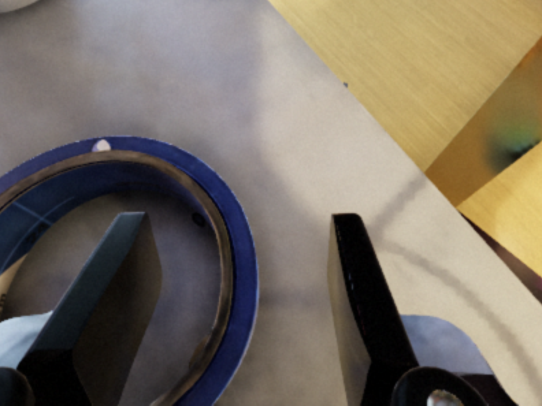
Operator: For alignment with the spot at (459,302), is a rightward move of the end effector required?
Robot: Yep.
Operator: For alignment with the spot at (211,56), is a rightward move of the end effector required?
Robot: Nope.
Operator: For alignment with the spot at (311,207), is a rightward move of the end effector required?
Robot: Yep.
Operator: Depth estimate for the spot at (311,207), please. Reply in plain English.
Robot: From the viewpoint of this photo, the spot at (311,207) is 13.8 cm away.
Operator: how much further does the gripper need to advance to be level with the spot at (459,302)
Reply in plain English.
Robot: Looking down the gripper's axis, the fingertips are behind the spot at (459,302) by 1.7 cm.
Operator: How far off is the spot at (211,56) from whoever took this picture? Reply in plain English.
Robot: The depth of the spot at (211,56) is 17.3 cm.
